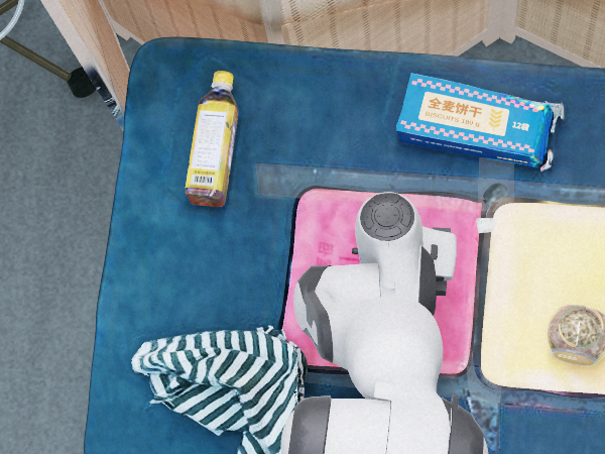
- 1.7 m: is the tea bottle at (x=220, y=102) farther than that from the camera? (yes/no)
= yes
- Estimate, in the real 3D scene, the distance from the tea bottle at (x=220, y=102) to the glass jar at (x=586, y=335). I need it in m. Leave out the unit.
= 0.66
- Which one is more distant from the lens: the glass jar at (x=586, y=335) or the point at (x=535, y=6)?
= point at (x=535, y=6)
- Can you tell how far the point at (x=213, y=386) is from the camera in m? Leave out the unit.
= 2.30
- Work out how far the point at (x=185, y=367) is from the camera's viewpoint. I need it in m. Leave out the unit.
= 2.30
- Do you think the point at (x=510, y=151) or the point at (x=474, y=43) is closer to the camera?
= point at (x=510, y=151)
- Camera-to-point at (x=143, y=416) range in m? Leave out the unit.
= 2.32
